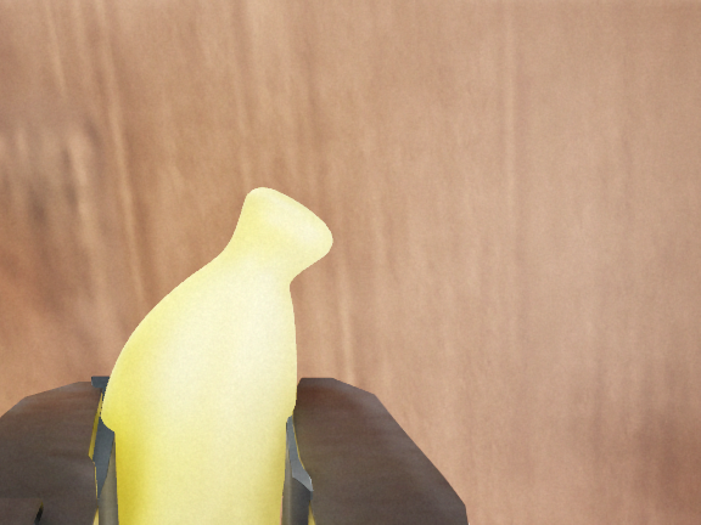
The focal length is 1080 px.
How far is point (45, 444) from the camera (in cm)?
12.2
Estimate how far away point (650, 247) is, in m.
0.175
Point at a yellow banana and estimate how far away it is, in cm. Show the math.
Location: (237, 398)
Edges: (126, 343), (296, 375)
Apparent size = sqrt((296 - 126)^2 + (375 - 343)^2) = 173 px
True size ≈ 2.1 cm
Depth = focal length * true size / apparent size = 1080 * 2.1 / 173 = 13.1 cm
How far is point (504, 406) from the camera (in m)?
0.186
